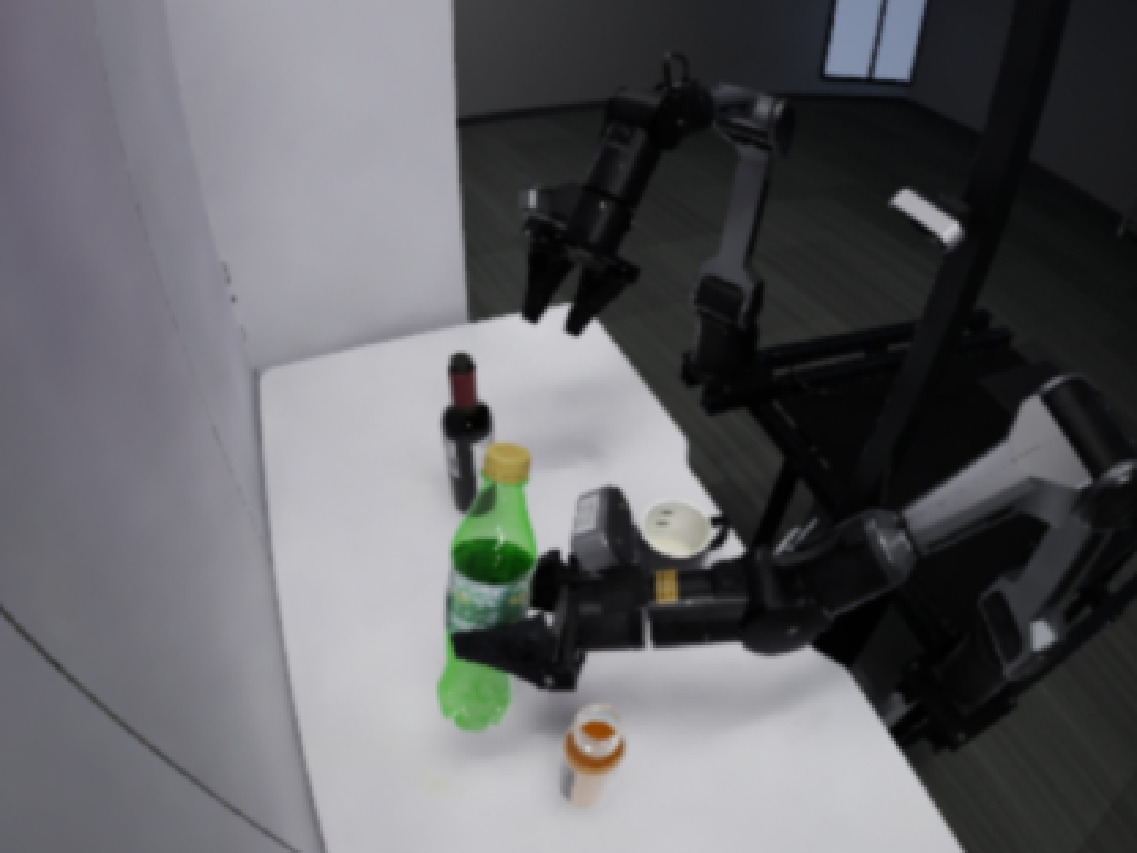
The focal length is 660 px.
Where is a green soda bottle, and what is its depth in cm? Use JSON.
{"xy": [501, 564], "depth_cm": 43.6}
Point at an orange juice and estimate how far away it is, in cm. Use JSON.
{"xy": [586, 783], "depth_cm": 50.7}
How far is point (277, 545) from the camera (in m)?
0.80
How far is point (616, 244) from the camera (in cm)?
61.0
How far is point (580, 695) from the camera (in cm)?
67.2
